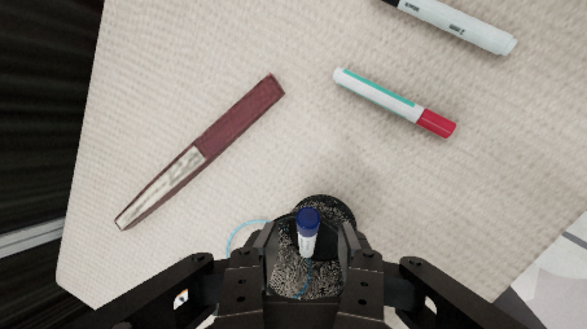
How wide do my fingers need to spread to hold the dark red strip? Tell me briefly.
Width-wise, the dark red strip comes in at 36 mm.
For this image, determine the depth of the white marker at <471, 29>. Use a full sentence.
Measured from the camera, the white marker at <471, 29> is 226 mm away.
How long would a straight line from the dark red strip at <207, 154> to the white marker at <471, 29> be? Use a full sentence.
Taking depth into account, the dark red strip at <207, 154> and the white marker at <471, 29> are 310 mm apart.
Report the depth value at the dark red strip. Use a full sentence.
From the viewpoint of this photo, the dark red strip is 330 mm away.
